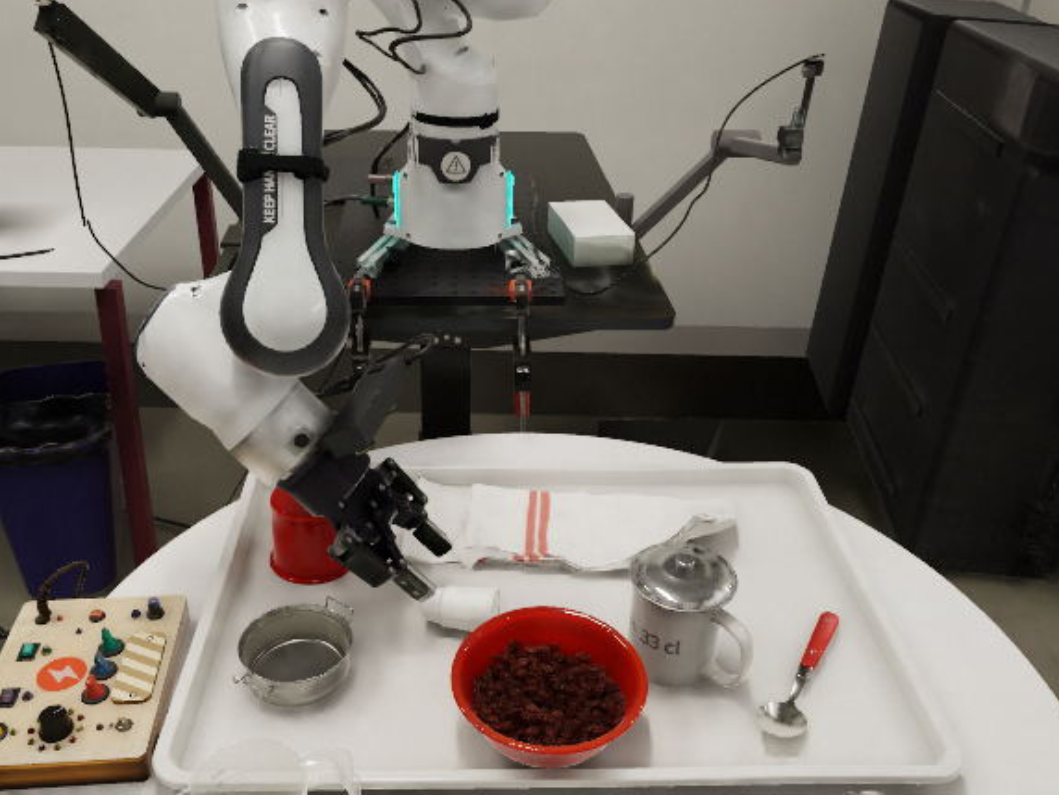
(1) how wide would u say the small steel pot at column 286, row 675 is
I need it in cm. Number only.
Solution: 10.0
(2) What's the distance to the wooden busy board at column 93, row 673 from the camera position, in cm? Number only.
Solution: 85.7
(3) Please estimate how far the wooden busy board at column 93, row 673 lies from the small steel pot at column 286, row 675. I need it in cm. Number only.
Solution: 16.1
